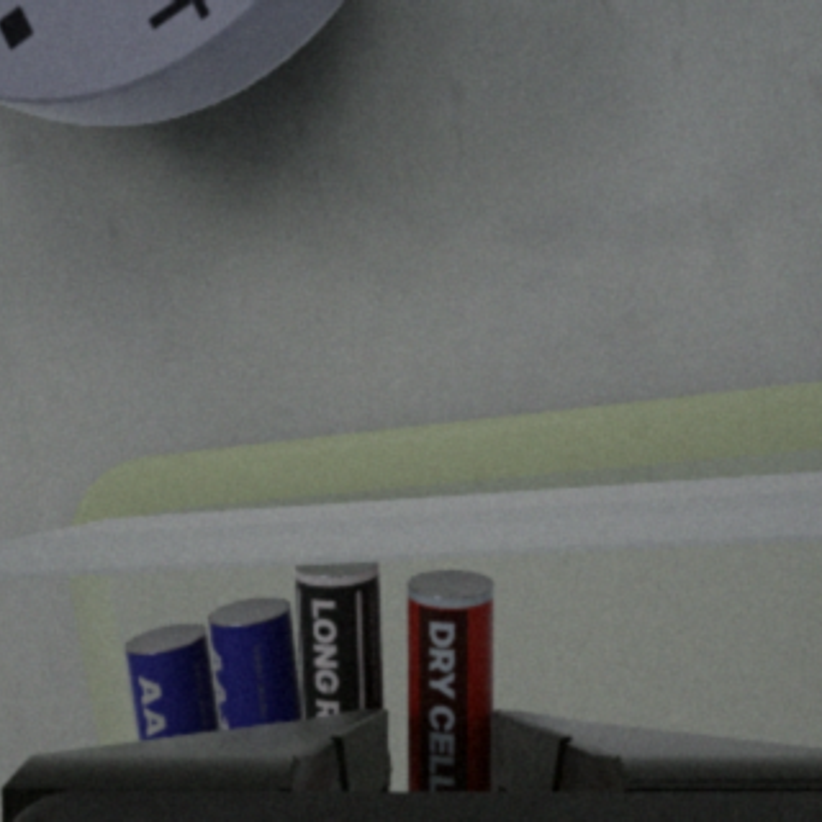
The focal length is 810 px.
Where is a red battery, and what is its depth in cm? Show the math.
Pixel: (450, 682)
Edges: (409, 680), (492, 680)
Apparent span = 492 - 409 = 83 px
Real span ≈ 1.3 cm
Distance from the camera = focal length · real span / apparent span = 810 · 1.3 / 83 = 12.7 cm
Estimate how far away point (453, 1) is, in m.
0.13
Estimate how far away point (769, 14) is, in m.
0.12
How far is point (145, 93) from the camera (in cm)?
10.8
